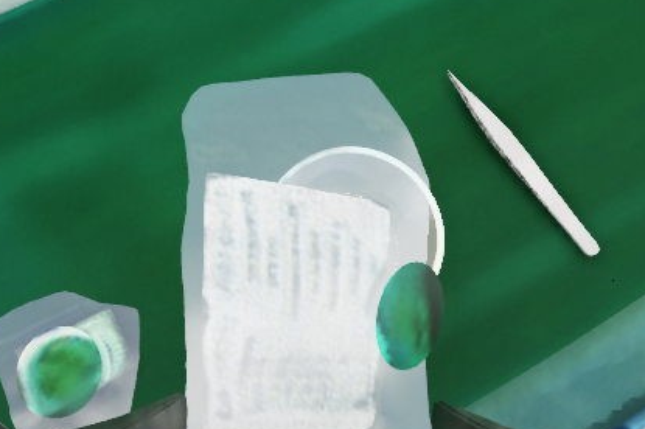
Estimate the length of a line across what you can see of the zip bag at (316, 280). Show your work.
True size ~ 7.3 cm
Edge pixels: (183, 280), (439, 280)
Size in the image = 439 - 183 = 256 px
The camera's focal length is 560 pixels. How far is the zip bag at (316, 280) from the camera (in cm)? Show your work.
Depth = focal length * true size / size in the image = 560 * 7.3 / 256 = 16.0 cm
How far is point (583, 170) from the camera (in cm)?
27.8
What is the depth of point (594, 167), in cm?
27.8
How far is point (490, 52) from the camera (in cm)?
29.8
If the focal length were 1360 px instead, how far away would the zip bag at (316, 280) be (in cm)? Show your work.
Depth = focal length * true size / size in the image = 1360 * 7.3 / 256 = 38.8 cm
